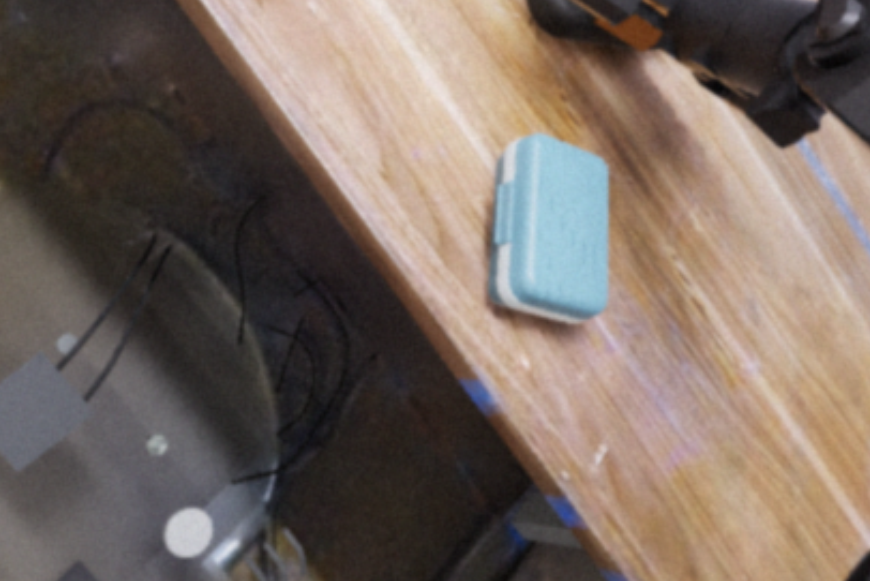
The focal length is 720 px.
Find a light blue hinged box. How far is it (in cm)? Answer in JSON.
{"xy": [556, 213], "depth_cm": 46.5}
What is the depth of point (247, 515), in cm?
120.4
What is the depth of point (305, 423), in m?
1.294
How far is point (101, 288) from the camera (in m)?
1.178
